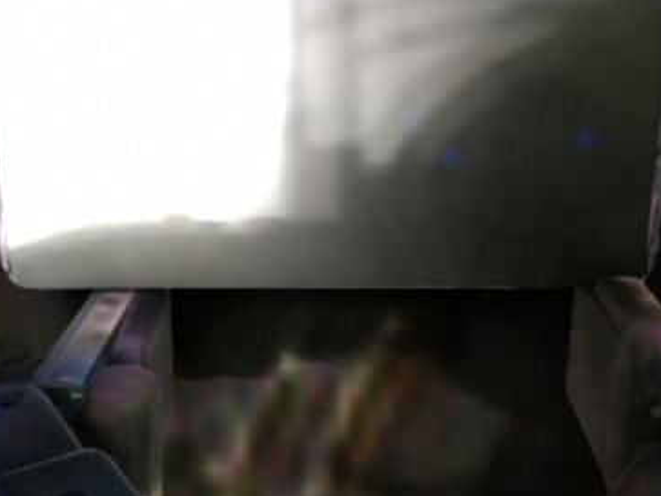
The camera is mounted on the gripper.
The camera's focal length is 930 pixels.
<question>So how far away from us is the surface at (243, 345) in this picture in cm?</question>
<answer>From where the picture was taken, the surface at (243, 345) is about 17.0 cm away.</answer>
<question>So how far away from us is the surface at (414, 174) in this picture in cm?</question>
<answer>From where the picture was taken, the surface at (414, 174) is about 13.8 cm away.</answer>
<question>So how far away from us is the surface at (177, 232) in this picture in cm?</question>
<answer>From where the picture was taken, the surface at (177, 232) is about 14.3 cm away.</answer>
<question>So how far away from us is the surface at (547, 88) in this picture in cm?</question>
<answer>From where the picture was taken, the surface at (547, 88) is about 13.3 cm away.</answer>
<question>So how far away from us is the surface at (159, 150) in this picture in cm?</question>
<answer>From where the picture was taken, the surface at (159, 150) is about 13.8 cm away.</answer>
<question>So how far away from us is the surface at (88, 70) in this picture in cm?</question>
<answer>From where the picture was taken, the surface at (88, 70) is about 13.5 cm away.</answer>
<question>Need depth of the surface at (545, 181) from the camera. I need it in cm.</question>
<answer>The distance from the camera to the surface at (545, 181) is 13.8 cm.</answer>
